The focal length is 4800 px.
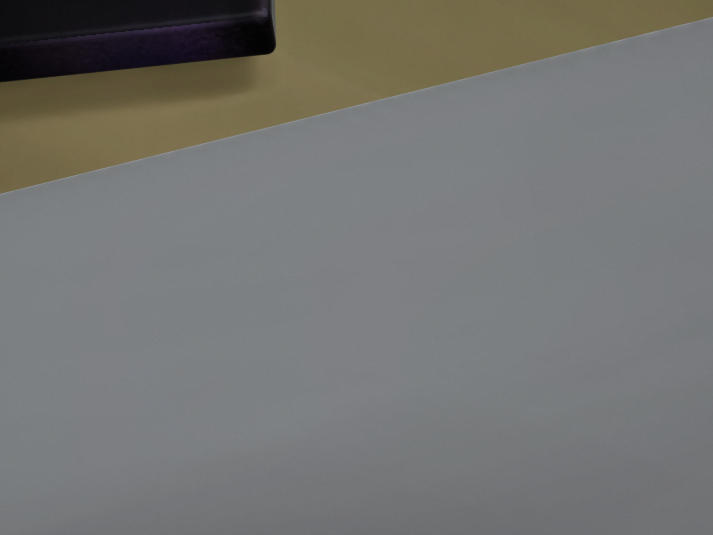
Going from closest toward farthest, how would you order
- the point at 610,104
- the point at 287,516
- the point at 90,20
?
1. the point at 287,516
2. the point at 610,104
3. the point at 90,20

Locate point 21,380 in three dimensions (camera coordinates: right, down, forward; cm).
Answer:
(-11.3, 3.8, 161.2)

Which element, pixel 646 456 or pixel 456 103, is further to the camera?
pixel 456 103

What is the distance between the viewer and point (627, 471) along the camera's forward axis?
1.55 m

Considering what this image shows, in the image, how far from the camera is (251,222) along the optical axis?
165.5 centimetres

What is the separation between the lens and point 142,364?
1611 millimetres

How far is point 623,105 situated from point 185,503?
231 mm

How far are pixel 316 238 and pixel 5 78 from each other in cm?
74.2

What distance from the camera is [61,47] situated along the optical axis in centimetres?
235.3

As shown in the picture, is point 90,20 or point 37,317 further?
point 90,20

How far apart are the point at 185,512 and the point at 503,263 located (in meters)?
0.15

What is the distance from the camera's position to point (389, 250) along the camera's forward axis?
5.371 feet

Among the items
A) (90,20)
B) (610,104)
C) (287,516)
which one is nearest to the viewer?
(287,516)

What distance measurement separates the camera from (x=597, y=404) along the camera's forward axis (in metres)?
1.57

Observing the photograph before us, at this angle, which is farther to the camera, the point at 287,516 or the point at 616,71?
the point at 616,71

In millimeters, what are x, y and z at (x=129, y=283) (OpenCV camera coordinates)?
(-78, 5, 1640)

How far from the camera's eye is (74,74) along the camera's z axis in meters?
2.37

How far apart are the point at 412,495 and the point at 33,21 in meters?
0.85

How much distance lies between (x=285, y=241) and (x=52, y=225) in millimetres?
84

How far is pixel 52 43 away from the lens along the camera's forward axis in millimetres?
2352

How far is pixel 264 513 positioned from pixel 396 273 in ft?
0.38

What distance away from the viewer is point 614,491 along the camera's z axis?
154.4 cm

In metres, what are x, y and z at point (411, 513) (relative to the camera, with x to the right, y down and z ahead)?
(0.018, 0.079, 1.547)
